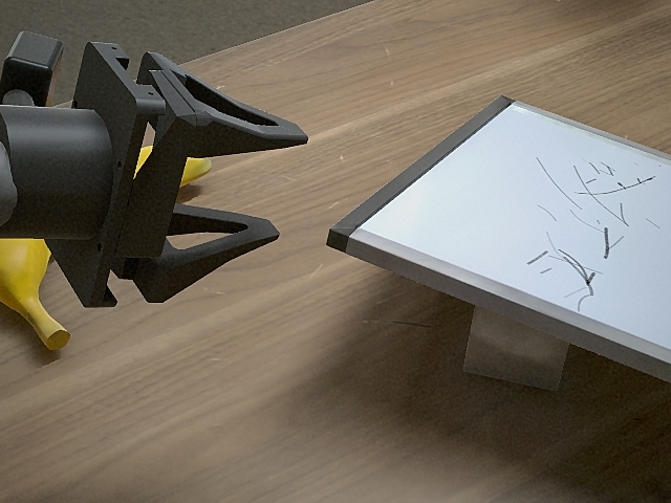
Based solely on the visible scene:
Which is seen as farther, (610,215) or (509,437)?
(610,215)

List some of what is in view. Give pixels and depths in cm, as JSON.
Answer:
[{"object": "small whiteboard", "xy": [613, 219], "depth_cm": 89.3}, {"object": "yellow toy banana", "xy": [23, 264], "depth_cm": 86.0}]

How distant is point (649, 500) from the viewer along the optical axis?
31.80 inches

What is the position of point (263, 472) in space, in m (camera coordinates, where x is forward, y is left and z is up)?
(0.803, 0.037, -0.114)

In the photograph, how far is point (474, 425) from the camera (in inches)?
32.93

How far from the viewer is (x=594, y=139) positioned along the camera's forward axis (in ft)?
3.287

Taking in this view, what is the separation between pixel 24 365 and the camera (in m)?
0.845

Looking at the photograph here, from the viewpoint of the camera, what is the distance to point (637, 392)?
2.831 feet

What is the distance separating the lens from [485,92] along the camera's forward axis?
1.055m

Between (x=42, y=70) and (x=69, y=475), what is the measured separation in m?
0.211

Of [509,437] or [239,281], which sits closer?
[509,437]

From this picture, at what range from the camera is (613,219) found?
2.930 ft

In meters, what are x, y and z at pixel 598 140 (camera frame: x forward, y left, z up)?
(1.002, -0.169, 0.071)

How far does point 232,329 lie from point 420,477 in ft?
0.469

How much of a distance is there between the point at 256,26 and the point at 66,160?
197.4cm

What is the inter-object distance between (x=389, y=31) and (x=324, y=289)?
26.7 cm

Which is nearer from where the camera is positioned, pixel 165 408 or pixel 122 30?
pixel 165 408

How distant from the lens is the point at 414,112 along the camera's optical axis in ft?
3.390
